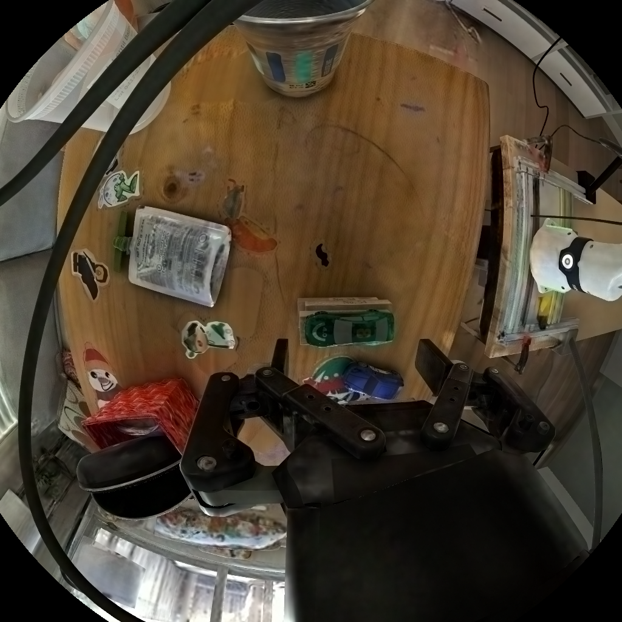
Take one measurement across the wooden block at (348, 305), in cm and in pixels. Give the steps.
Actual span ≈ 7.5 cm
Edge pixels: (305, 304), (392, 306)
Apparent span = sqrt((392 - 305)^2 + (306 - 304)^2) = 87 px
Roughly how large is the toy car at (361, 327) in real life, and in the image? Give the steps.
Actual span ≈ 7.0 cm
Edge pixels: (304, 330), (394, 326)
Apparent span = sqrt((394 - 304)^2 + (330 - 326)^2) = 90 px
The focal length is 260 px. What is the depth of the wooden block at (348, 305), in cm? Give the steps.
Distance = focal length * actual span / apparent span = 260 * 7.5 / 87 = 22.4 cm
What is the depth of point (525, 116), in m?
0.867
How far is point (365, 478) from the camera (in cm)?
6.1
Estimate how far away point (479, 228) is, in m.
0.221
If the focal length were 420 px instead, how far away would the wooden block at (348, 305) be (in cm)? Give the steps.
Distance = focal length * actual span / apparent span = 420 * 7.5 / 87 = 36.2 cm
